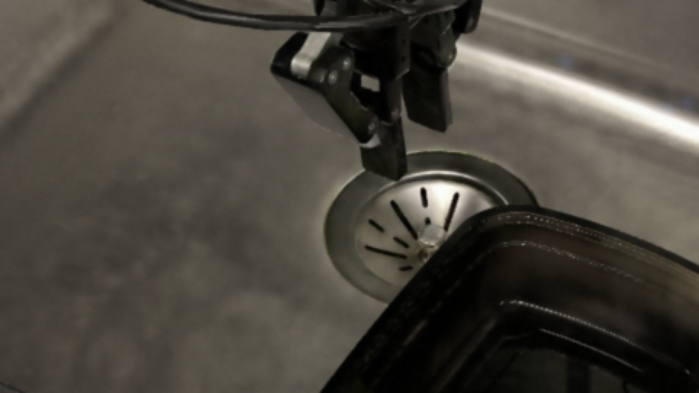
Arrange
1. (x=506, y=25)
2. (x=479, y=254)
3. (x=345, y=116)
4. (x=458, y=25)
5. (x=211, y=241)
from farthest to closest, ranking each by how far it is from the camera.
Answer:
(x=506, y=25), (x=211, y=241), (x=479, y=254), (x=458, y=25), (x=345, y=116)

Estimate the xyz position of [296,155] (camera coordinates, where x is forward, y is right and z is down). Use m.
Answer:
(0.930, -0.029, -0.023)

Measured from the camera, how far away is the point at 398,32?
2.338ft

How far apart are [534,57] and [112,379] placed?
0.303 m

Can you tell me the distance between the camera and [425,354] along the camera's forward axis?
2.620 ft

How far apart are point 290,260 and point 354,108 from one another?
18.2cm

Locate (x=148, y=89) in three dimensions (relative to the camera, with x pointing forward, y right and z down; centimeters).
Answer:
(97.4, -11.6, -6.2)

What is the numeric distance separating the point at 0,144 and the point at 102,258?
11.3 cm

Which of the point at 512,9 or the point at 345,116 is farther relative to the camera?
the point at 512,9

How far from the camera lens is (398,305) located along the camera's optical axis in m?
0.783

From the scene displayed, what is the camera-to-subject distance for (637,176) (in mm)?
901

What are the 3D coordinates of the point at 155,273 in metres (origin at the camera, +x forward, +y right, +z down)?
(0.872, -0.101, 0.040)

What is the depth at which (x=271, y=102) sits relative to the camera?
3.149 feet

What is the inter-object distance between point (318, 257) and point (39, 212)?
0.510 ft

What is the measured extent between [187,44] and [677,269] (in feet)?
1.151

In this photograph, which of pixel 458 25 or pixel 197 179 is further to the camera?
pixel 197 179

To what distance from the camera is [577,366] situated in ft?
2.662

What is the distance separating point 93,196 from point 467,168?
0.673 feet

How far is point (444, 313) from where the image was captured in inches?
31.68

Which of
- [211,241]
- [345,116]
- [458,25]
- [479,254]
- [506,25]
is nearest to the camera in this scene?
[345,116]

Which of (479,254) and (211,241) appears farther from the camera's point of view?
(211,241)

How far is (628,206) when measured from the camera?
0.887m

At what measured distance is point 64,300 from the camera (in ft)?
2.827
